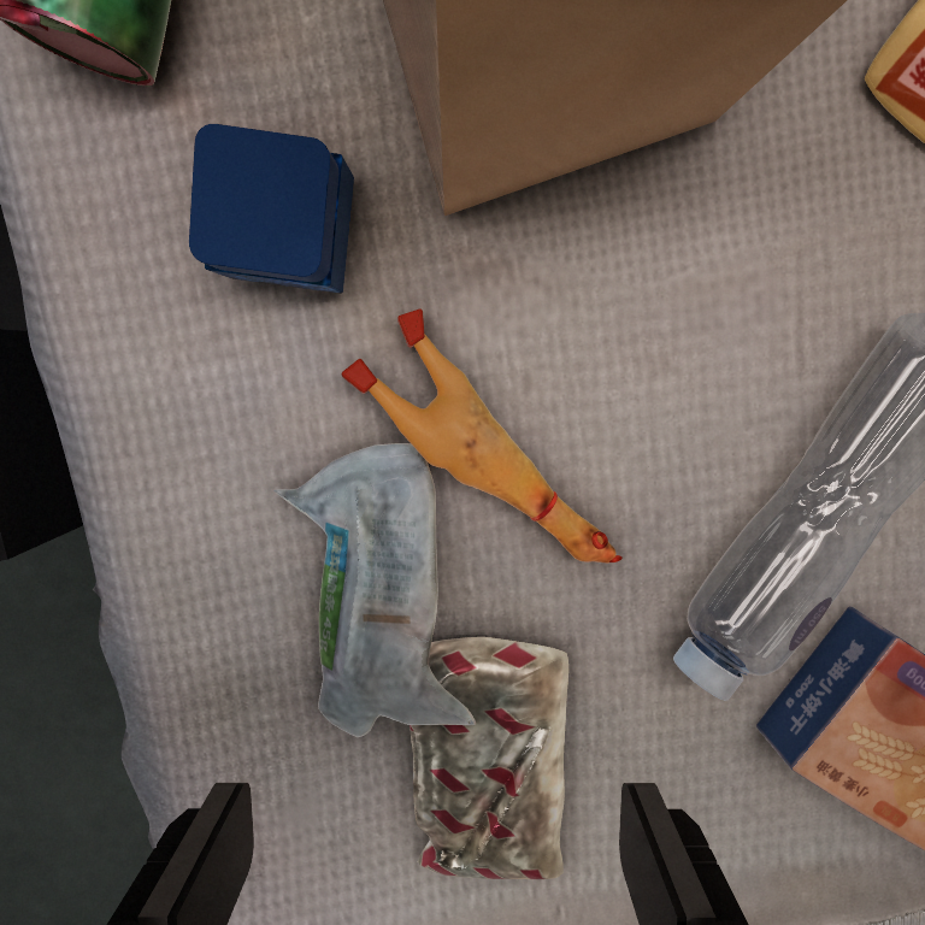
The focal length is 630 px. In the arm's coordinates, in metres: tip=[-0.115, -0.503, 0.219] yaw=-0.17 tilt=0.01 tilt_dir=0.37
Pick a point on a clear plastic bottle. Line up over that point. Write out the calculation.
Clear plastic bottle: at (888, 390)
Going straight down, the gripper lands at: (448, 533)
Error right in the picture ≈ 0.226 m
Error up in the picture ≈ 0.089 m
Picture right, in the arm's axes = (cos(yaw), sin(yaw)) = (cos(-0.17), sin(-0.17)) = (0.986, -0.169)
Picture up, in the arm's axes = (-sin(yaw), cos(yaw)) = (0.169, 0.986)
Move = error right × picture right + error up × picture up = 0.226 × (0.986, -0.169) + 0.089 × (0.169, 0.986) = (0.238, 0.050) m
Goal = tip + move = (-0.115, -0.503) + (0.238, 0.050) = (0.123, -0.453) m
Length of the move = √(0.238² + 0.050²) = 0.243 m
Lined up already (within 0.02 m)? 0.243 ≥ 0.02, so no
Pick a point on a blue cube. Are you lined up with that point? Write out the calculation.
Blue cube: at (275, 190)
Going straight down, the gripper lands at: (448, 533)
Error right in the picture ≈ -0.079 m
Error up in the picture ≈ 0.180 m
Picture right, in the arm's axes = (cos(yaw), sin(yaw)) = (cos(-0.17), sin(-0.17)) = (0.986, -0.169)
Picture up, in the arm's axes = (-sin(yaw), cos(yaw)) = (0.169, 0.986)
Move = error right × picture right + error up × picture up = -0.079 × (0.986, -0.169) + 0.180 × (0.169, 0.986) = (-0.047, 0.191) m
Goal = tip + move = (-0.115, -0.503) + (-0.047, 0.191) = (-0.162, -0.312) m
Length of the move = √((-0.047)² + 0.191²) = 0.197 m
Lined up (within 0.02 m)? 0.197 ≥ 0.02, so no
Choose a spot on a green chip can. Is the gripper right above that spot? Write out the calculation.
Green chip can: at (143, 23)
Going straight down, the gripper lands at: (448, 533)
Error right in the picture ≈ -0.141 m
Error up in the picture ≈ 0.259 m
Picture right, in the arm's axes = (cos(yaw), sin(yaw)) = (cos(-0.17), sin(-0.17)) = (0.986, -0.169)
Picture up, in the arm's axes = (-sin(yaw), cos(yaw)) = (0.169, 0.986)
Move = error right × picture right + error up × picture up = -0.141 × (0.986, -0.169) + 0.259 × (0.169, 0.986) = (-0.095, 0.279) m
Goal = tip + move = (-0.115, -0.503) + (-0.095, 0.279) = (-0.210, -0.224) m
Length of the move = √((-0.095)² + 0.279²) = 0.295 m
Lined up (within 0.02 m)? 0.295 ≥ 0.02, so no
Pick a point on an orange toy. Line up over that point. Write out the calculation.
Orange toy: at (460, 436)
Going straight down, the gripper lands at: (448, 533)
Error right in the picture ≈ 0.007 m
Error up in the picture ≈ 0.063 m
Picture right, in the arm's axes = (cos(yaw), sin(yaw)) = (cos(-0.17), sin(-0.17)) = (0.986, -0.169)
Picture up, in the arm's axes = (-sin(yaw), cos(yaw)) = (0.169, 0.986)
Move = error right × picture right + error up × picture up = 0.007 × (0.986, -0.169) + 0.063 × (0.169, 0.986) = (0.018, 0.061) m
Goal = tip + move = (-0.115, -0.503) + (0.018, 0.061) = (-0.097, -0.442) m
Length of the move = √(0.018² + 0.061²) = 0.064 m
Lined up already (within 0.02 m)? 0.064 ≥ 0.02, so no
